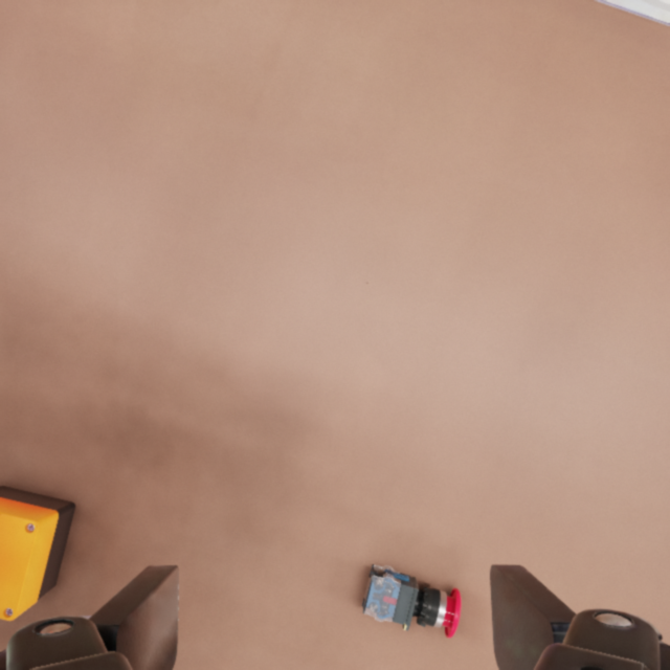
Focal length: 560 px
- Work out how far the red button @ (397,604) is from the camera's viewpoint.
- About 463 mm
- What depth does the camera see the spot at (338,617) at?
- About 492 mm
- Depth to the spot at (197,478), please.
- About 500 mm
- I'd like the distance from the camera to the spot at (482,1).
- About 526 mm
